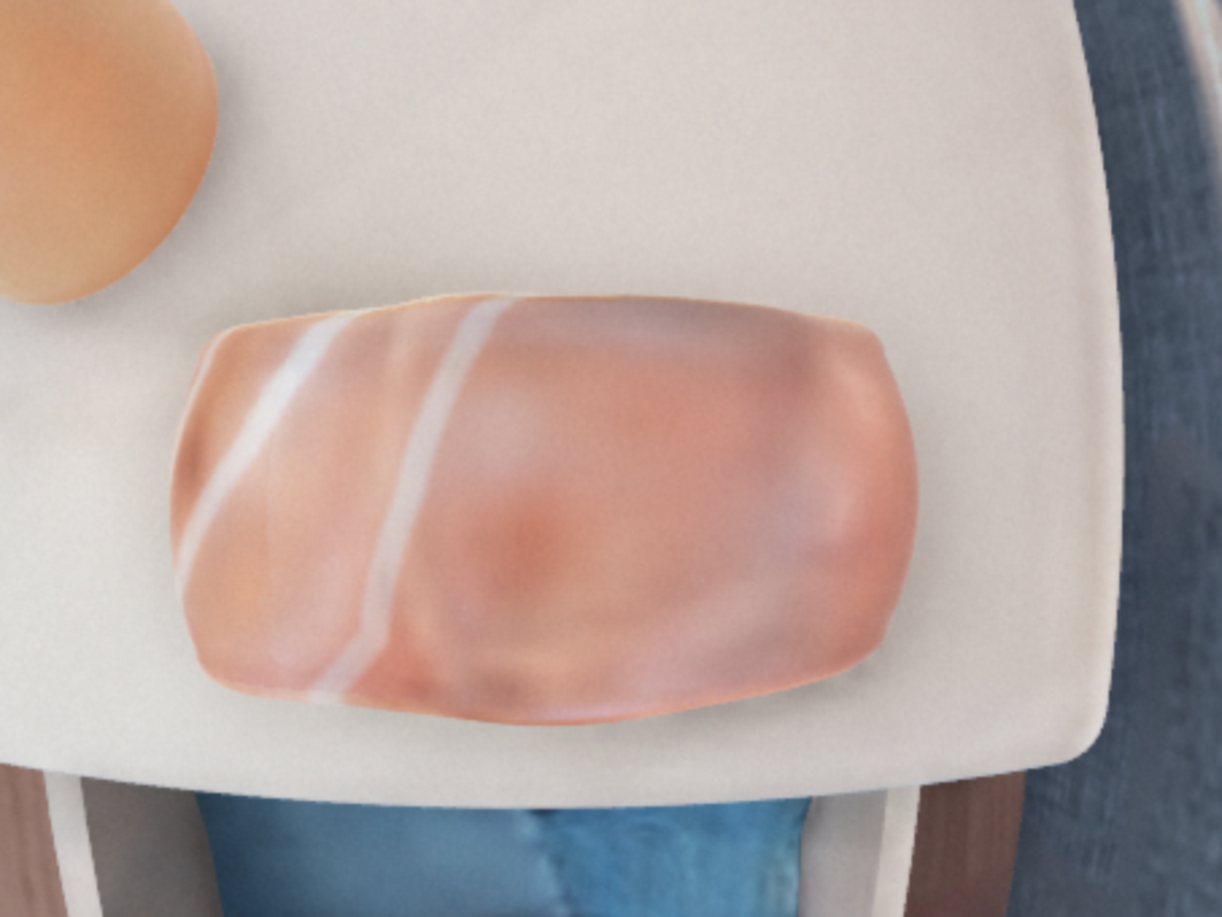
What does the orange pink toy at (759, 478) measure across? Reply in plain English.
My estimate is 1.1 inches.
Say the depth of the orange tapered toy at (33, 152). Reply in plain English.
It's roughly 2.2 inches from the lens.
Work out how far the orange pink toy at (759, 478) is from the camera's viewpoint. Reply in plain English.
Maybe 2.1 inches.
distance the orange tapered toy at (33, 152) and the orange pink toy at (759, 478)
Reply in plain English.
Around 2.3 inches.
